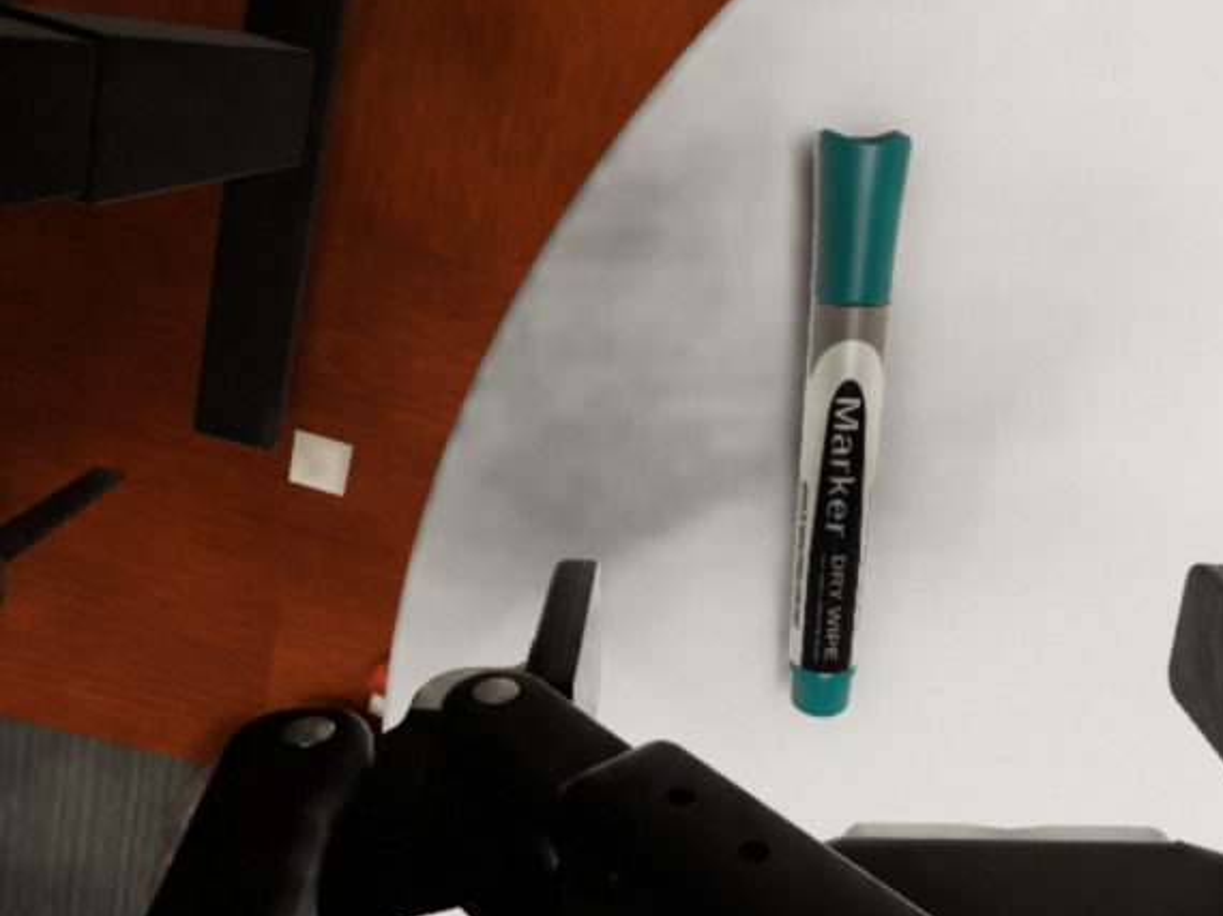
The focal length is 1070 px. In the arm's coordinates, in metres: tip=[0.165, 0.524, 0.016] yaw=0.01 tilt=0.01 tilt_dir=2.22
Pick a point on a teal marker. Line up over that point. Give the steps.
Teal marker: at (842, 189)
Going straight down, the gripper lands at: (833, 464)
Gap right in the image ~ -0.001 m
Gap up in the image ~ 0.056 m
Image right, in the arm's axes = (cos(yaw), sin(yaw)) = (cos(0.01), sin(0.01)) = (1.000, 0.010)
Image up, in the arm's axes = (-sin(yaw), cos(yaw)) = (-0.010, 1.000)
Move = gap right * image right + gap up * image up = -0.001 * (1.000, 0.010) + 0.056 * (-0.010, 1.000) = (-0.002, 0.056) m
Target = tip + move = (0.165, 0.524) + (-0.002, 0.056) = (0.163, 0.580) m
Distance to move = sqrt((-0.002)**2 + 0.056**2) = 0.056 m
Lined up to begin with (within 0.02 m)? 0.056 >= 0.02, so no
